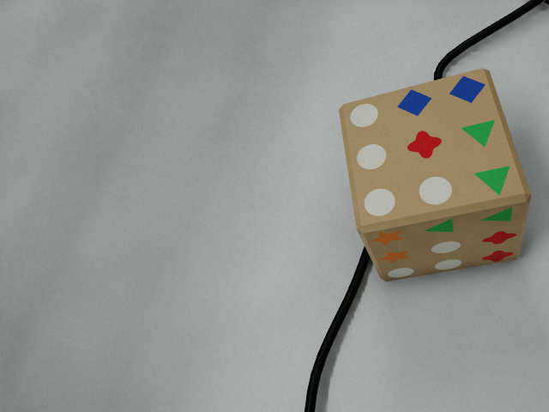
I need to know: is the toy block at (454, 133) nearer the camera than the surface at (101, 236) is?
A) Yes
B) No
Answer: A
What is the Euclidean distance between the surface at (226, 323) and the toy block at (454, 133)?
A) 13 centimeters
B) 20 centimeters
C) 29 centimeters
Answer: A
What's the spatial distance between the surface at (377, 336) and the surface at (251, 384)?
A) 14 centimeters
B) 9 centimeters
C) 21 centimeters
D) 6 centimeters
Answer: D
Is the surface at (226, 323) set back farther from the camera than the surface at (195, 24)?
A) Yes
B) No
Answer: B
